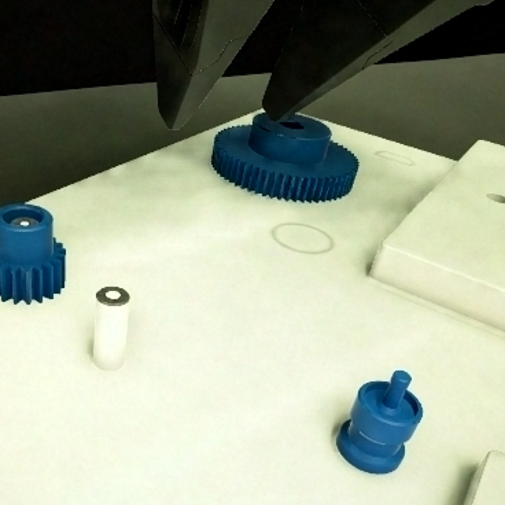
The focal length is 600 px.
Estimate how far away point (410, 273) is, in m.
0.19
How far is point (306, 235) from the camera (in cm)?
21.7
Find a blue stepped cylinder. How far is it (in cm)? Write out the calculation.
Location: (380, 410)
Opposite edges: (358, 469), (407, 371)
Apparent size = √((407 - 358)² + (469 - 371)²) = 110 px
Real size ≈ 2.4 cm
Distance = focal length × real size / apparent size = 600 × 2.4 / 110 = 13.1 cm
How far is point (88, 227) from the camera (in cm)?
20.2
